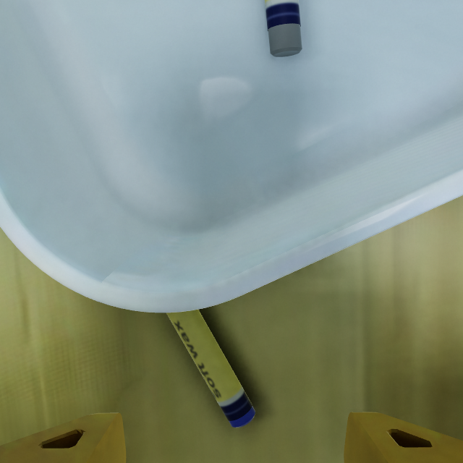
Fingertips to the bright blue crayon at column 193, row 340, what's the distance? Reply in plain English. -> Straight-line range from the fingertips to the bright blue crayon at column 193, row 340: 8.1 cm.
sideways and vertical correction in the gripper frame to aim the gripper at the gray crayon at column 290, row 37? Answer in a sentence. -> The in-plane displacement from the gripper axis to the gray crayon at column 290, row 37 amounts to 1.9 cm to the right and 6.2 cm up.
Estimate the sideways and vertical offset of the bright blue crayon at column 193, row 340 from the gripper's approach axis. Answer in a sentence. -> To line the gripper up with the bright blue crayon at column 193, row 340 in its own frame, it should move 1.3 cm to the left and 3.4 cm down.
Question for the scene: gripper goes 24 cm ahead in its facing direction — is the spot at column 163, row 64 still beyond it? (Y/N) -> N
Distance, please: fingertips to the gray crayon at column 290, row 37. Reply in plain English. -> Distance from the fingertips to the gray crayon at column 290, row 37: 11.4 cm.
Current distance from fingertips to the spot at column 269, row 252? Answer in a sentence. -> The spot at column 269, row 252 lies roughly 4.2 cm from the fingertips.
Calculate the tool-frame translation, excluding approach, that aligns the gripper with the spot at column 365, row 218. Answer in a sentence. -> The in-plane displacement from the gripper axis to the spot at column 365, row 218 amounts to 2.9 cm to the right and 3.0 cm up.
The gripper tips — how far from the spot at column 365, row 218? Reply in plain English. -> Straight-line range from the fingertips to the spot at column 365, row 218: 5.2 cm.
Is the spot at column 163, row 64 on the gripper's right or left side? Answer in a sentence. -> To reach the spot at column 163, row 64, the hand has to go left.
